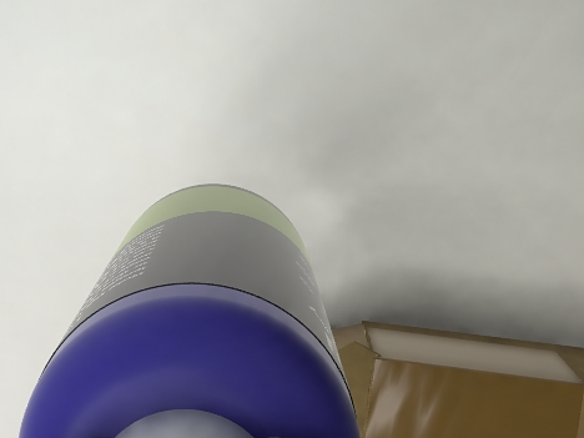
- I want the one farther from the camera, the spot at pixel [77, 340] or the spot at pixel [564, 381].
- Of the spot at pixel [77, 340] and the spot at pixel [564, 381], the more remote from the camera is the spot at pixel [564, 381].
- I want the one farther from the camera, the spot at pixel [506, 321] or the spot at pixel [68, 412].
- Of the spot at pixel [506, 321] and the spot at pixel [68, 412], the more remote from the camera is the spot at pixel [506, 321].
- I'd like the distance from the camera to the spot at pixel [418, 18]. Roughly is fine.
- The scene depth at the spot at pixel [418, 18] is 36 cm.
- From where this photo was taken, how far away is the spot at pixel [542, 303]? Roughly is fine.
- From the viewpoint of this photo, the spot at pixel [542, 303] is 37 cm away.
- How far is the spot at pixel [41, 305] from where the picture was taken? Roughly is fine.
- The spot at pixel [41, 305] lies at roughly 37 cm from the camera.
